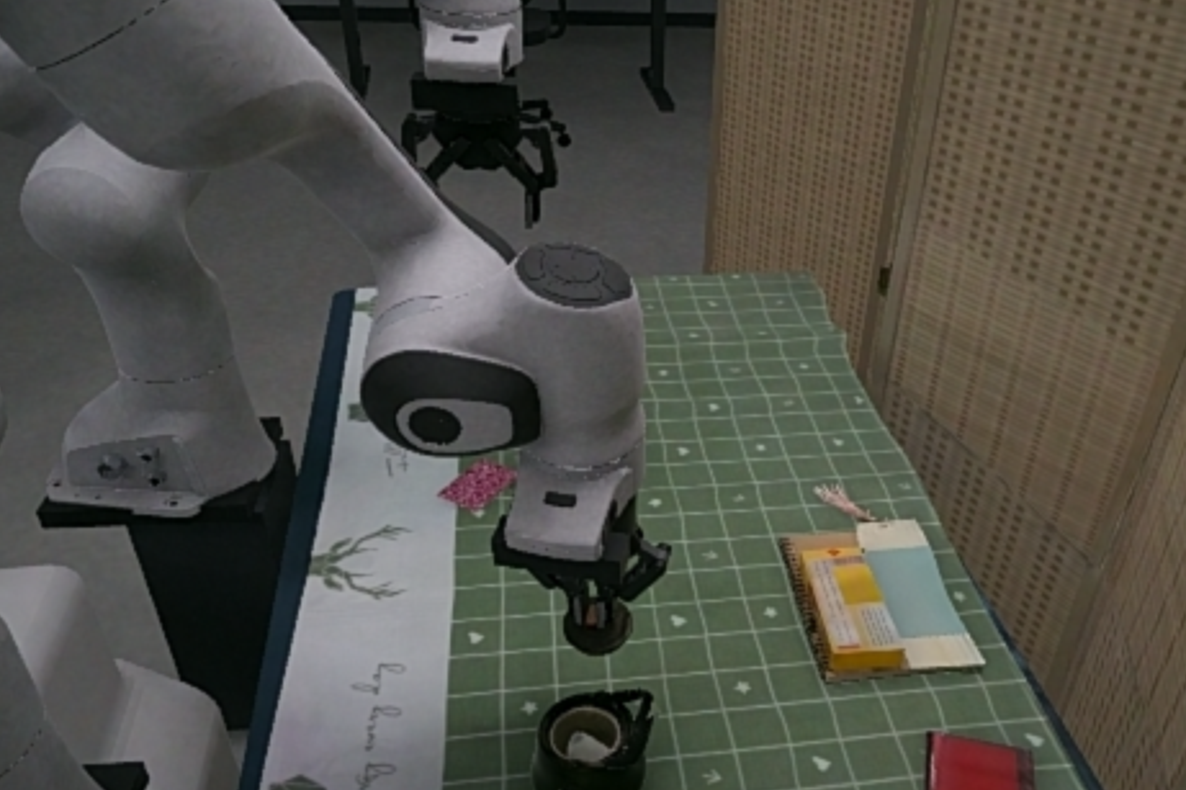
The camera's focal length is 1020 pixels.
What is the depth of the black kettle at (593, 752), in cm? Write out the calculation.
Actual span: about 9.3 cm
Edge pixels: (535, 744), (645, 759)
Apparent span = sqrt((645 - 535)^2 + (759 - 744)^2) = 111 px
Distance = focal length * actual span / apparent span = 1020 * 9.3 / 111 = 85.5 cm
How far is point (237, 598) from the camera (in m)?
1.164
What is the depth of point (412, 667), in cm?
93.3
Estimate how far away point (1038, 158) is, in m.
1.161
